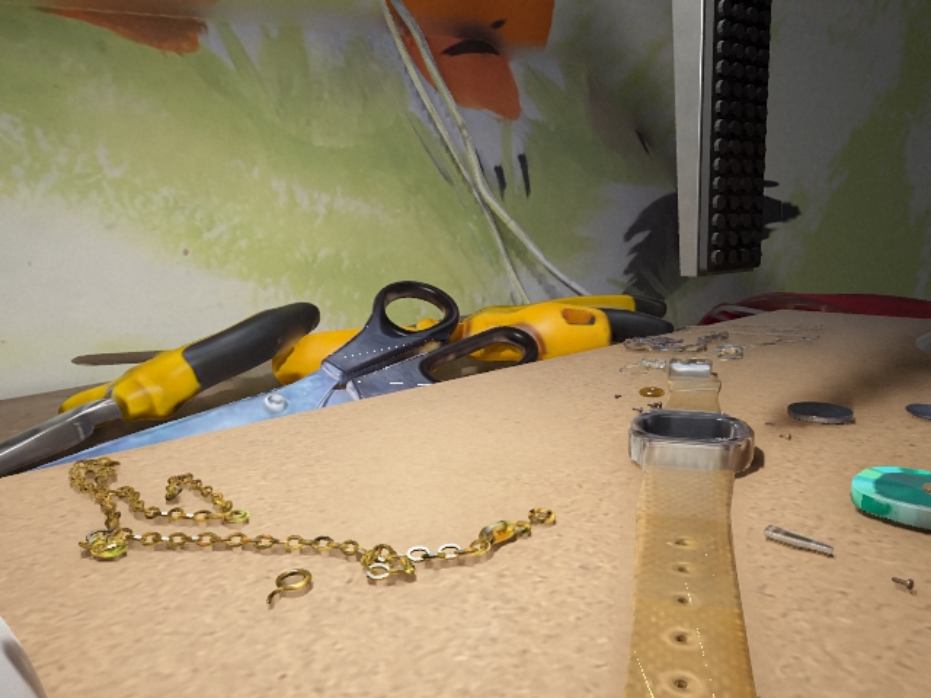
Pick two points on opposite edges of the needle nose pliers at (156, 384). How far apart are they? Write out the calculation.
Physical size ≈ 2.4 cm
Endpoints: (146, 362), (171, 417)
Size in pixels = √((171 - 146)² + (417 - 362)²) = 60 px
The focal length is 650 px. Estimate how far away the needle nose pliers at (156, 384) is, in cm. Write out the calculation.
Distance from the camera = focal length × physical size / size in pixels = 650 × 2.4 / 60 = 26.0 cm
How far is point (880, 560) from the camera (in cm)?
10.5
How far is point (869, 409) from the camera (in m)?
0.188
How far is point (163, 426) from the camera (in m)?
0.206
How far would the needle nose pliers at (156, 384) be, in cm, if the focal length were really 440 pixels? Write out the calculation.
Distance from the camera = focal length × physical size / size in pixels = 440 × 2.4 / 60 = 17.6 cm
